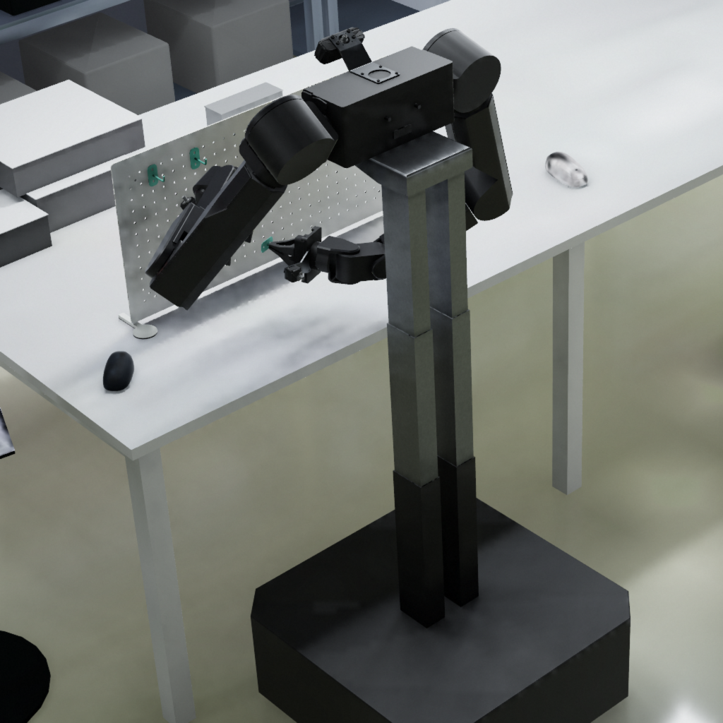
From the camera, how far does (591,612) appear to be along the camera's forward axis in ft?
12.491

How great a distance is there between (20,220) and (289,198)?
0.605 metres

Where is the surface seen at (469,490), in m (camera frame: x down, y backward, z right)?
(0.253, -3.711, 0.213)

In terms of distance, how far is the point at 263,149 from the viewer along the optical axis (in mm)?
3212

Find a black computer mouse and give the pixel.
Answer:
(118, 360)

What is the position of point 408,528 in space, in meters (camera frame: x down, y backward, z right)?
(0.327, -3.696, 0.092)

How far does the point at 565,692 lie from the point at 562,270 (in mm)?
994

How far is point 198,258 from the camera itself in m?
3.371

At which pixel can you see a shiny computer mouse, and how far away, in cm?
(571, 174), 429.0 cm

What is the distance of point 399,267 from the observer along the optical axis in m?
3.380

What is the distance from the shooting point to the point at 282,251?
380.6 centimetres

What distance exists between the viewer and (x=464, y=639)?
3.759 meters

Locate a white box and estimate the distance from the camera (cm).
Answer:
(59, 144), 423.9 cm

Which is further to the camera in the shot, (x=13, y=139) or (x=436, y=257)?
(x=13, y=139)

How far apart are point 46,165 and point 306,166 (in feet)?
3.726

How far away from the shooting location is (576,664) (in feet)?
12.191

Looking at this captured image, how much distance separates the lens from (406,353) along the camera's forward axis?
346.6cm

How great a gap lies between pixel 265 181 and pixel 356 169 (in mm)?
880

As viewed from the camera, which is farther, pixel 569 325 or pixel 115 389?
pixel 569 325

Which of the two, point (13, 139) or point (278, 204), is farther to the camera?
point (13, 139)
